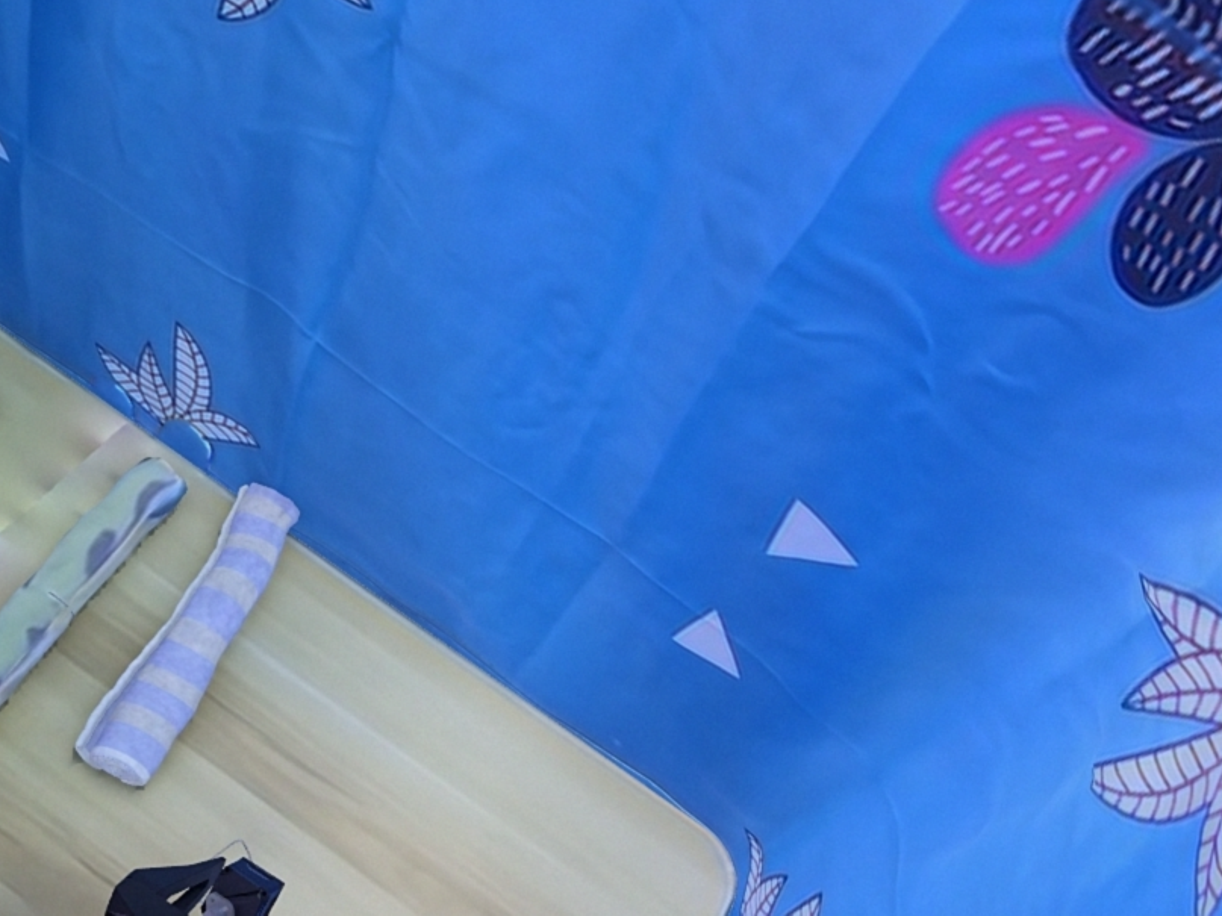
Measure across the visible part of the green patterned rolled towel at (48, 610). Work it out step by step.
True span ≈ 4.4 cm
Opposite edges: (21, 586), (66, 626)
Apparent span = √((66 - 21)² + (626 - 586)²) = 60 px
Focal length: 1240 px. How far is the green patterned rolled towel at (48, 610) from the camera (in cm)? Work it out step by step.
Depth = focal length · true span / apparent span = 1240 · 4.4 / 60 = 90.9 cm
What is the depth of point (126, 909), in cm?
63.2
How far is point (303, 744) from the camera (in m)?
0.922
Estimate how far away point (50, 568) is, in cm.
90.3
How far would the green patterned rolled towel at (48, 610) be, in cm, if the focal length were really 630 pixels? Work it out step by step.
Depth = focal length · true span / apparent span = 630 · 4.4 / 60 = 46.2 cm
